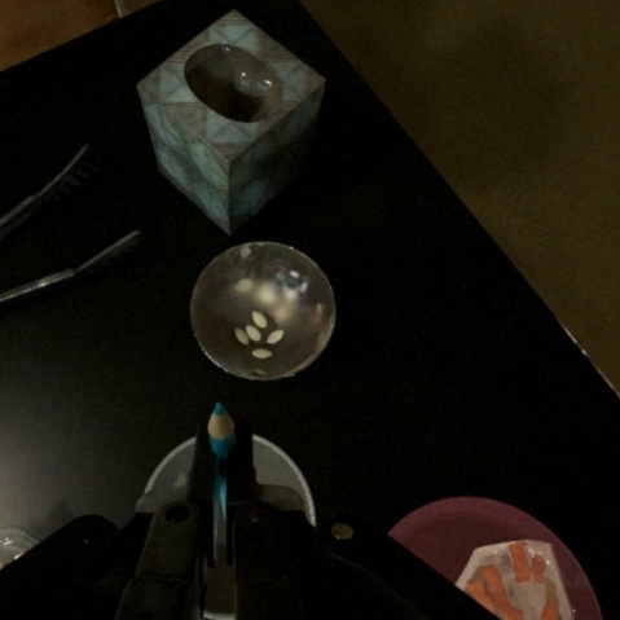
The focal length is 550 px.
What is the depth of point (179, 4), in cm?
64.8
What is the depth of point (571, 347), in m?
0.52
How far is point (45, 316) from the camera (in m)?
0.53
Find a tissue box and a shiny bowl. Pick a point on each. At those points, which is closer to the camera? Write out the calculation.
Tissue box: pixel (229, 130), depth: about 43.7 cm
Shiny bowl: pixel (253, 286), depth: about 52.0 cm
Compare the depths: 43.7 < 52.0
Closer: tissue box
